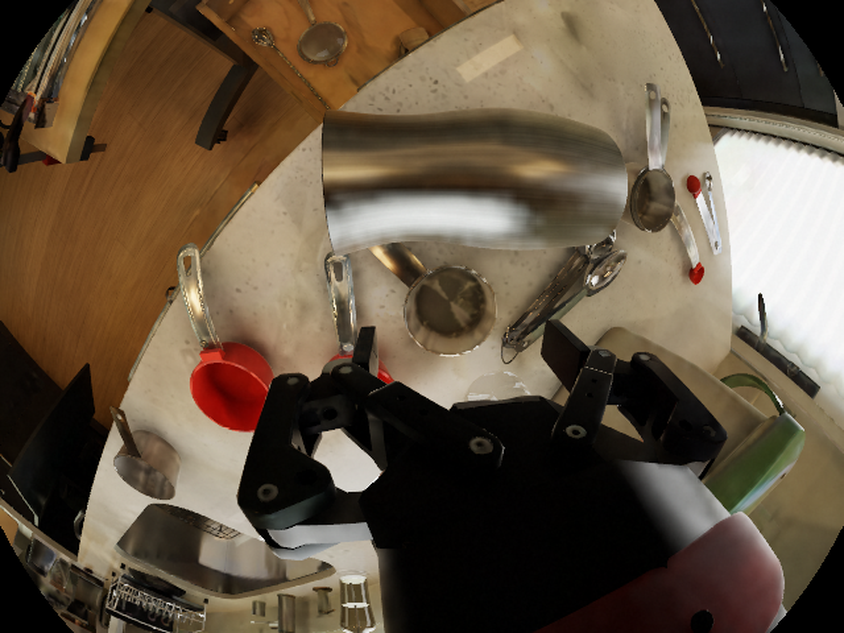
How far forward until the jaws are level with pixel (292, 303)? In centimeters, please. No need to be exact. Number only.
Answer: 7
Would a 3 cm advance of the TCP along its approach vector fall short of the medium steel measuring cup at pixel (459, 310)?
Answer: yes
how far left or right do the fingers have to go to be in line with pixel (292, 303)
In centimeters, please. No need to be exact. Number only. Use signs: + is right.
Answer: -11
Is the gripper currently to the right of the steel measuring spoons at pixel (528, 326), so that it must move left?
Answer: no
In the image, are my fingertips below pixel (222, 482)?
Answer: no
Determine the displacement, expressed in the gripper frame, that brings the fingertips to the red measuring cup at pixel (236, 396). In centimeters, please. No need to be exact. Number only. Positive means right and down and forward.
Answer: -18, 9, 6
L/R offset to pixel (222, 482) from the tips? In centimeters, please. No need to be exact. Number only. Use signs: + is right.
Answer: -26
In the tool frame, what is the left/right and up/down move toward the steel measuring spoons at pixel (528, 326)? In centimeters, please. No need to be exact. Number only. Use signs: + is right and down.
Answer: 8, 4
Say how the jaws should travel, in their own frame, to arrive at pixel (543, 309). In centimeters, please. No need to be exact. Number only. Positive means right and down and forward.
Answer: 9, 2, 8
